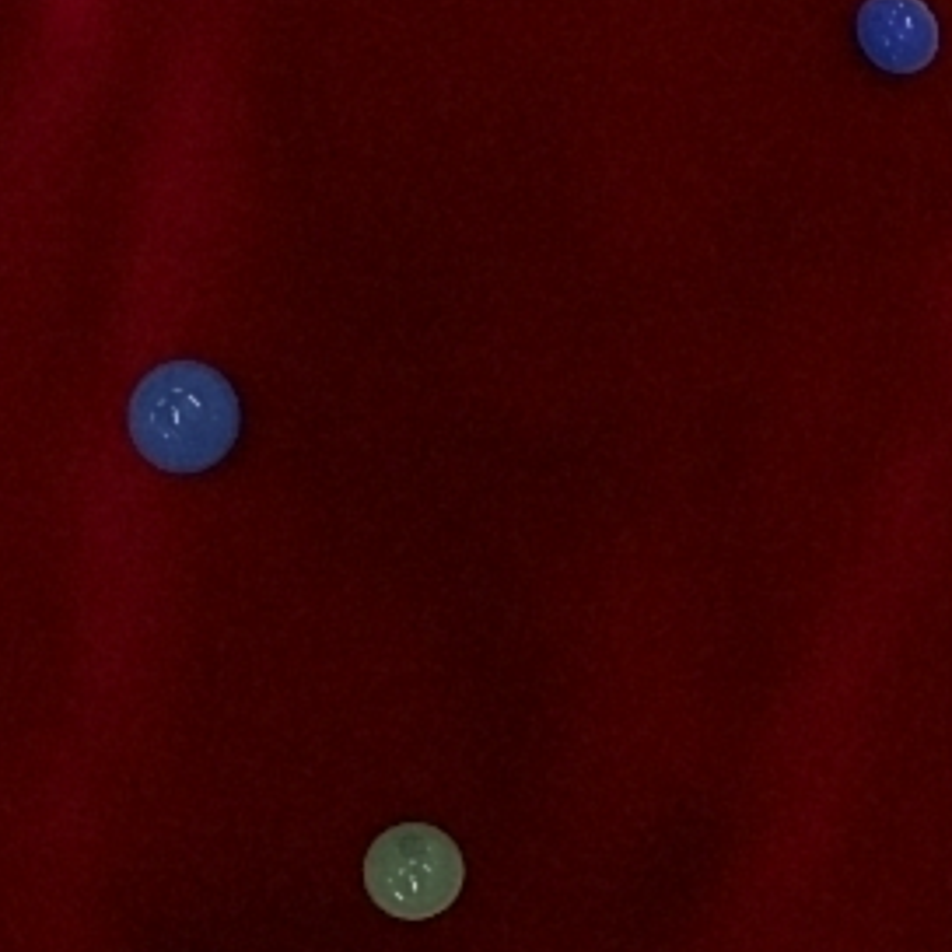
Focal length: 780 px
Q: Could you tell me whether the blue marble at pixel column 169, row 432 would fit into a gap 30 millimetres wide? Write 1 for yes and 0 for no.
A: 1
Q: Camera distance of the green marble at pixel column 397, row 862?
A: About 92 millimetres.
Q: Depth reading at the blue marble at pixel column 169, row 432?
A: 85 millimetres from the camera.
